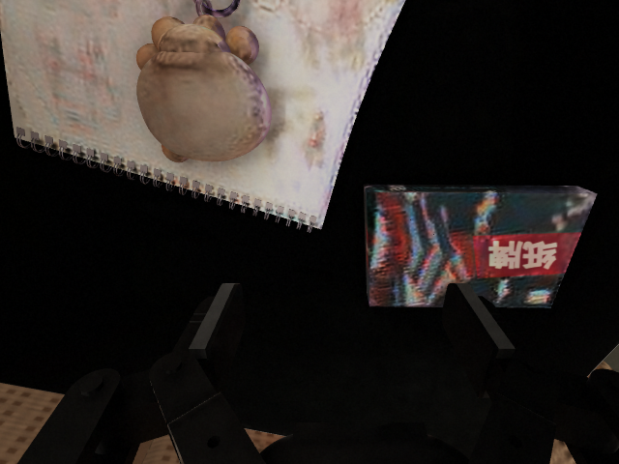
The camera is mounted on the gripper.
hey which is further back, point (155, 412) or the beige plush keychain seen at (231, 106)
beige plush keychain seen at (231, 106)
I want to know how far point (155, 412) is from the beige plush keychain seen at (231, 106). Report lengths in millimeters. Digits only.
134
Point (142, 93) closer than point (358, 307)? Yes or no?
yes
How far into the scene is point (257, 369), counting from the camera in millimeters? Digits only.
306
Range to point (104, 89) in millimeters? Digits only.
194
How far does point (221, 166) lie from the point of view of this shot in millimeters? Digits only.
210
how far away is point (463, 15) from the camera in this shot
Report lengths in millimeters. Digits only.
176
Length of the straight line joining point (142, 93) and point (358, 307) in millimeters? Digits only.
215
